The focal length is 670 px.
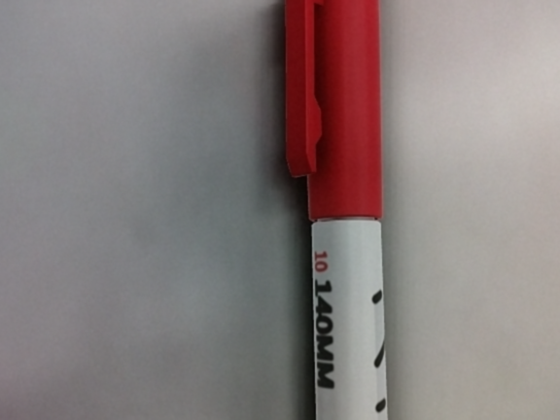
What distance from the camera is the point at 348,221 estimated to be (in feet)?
0.304

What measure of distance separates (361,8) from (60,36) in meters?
0.050

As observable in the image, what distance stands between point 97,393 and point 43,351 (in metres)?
0.011

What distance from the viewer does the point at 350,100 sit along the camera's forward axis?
9.4 centimetres

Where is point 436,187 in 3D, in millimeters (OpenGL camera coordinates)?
(24, 4, -104)

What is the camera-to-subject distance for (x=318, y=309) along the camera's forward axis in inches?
3.70

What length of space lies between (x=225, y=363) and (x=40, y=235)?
3.5 centimetres

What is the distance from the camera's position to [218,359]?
4.04 inches

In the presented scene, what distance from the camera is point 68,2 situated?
11.1 centimetres

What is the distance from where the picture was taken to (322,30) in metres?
0.096

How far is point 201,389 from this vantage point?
0.102 meters

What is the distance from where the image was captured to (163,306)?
104mm

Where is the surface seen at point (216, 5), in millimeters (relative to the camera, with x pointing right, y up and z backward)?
(-10, 33, -109)
